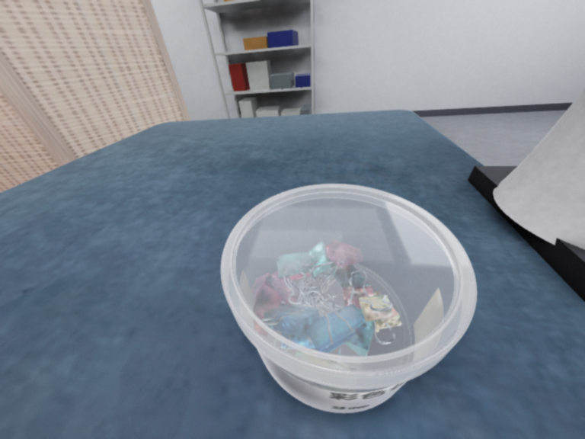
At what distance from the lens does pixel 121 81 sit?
0.768 metres

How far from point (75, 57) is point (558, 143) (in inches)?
43.81

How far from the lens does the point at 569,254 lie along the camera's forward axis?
0.471ft

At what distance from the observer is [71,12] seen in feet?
2.069

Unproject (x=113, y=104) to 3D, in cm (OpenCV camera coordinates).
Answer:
(-65.4, -42.0, 77.0)

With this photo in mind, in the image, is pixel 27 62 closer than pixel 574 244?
No

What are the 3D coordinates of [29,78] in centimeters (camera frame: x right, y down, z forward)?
(-75.5, -40.5, 60.3)

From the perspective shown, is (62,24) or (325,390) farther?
(62,24)

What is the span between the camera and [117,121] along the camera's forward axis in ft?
2.600

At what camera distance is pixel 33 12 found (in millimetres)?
578

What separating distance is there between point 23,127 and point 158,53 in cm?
51.4

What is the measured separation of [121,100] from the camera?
0.784 metres

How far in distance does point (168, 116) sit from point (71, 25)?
34.3cm

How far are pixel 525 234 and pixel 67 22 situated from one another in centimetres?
115.1

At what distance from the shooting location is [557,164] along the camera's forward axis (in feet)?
0.503

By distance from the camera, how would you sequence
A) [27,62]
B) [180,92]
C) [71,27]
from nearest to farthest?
[27,62]
[71,27]
[180,92]

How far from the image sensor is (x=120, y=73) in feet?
2.496

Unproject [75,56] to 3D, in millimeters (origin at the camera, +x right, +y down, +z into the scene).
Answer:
(-684, -511, 661)

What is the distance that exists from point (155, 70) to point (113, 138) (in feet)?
1.052

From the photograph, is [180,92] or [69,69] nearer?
[69,69]

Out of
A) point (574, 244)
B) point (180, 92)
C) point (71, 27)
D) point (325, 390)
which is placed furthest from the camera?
point (180, 92)

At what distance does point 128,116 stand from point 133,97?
0.248ft

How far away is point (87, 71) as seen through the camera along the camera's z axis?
0.693 m
